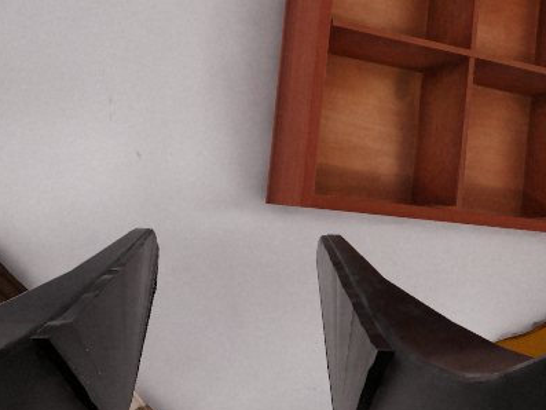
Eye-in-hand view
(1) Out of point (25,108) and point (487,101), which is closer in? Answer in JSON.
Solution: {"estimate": "point (25,108)"}
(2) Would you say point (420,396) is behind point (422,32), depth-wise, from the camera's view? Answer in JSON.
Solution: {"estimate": false}
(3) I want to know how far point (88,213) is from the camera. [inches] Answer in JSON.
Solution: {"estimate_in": 10.9}
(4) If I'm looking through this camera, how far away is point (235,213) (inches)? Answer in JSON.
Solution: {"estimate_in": 11.9}
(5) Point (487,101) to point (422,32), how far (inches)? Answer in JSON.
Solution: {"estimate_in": 2.4}
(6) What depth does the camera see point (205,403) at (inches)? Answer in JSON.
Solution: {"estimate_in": 11.8}
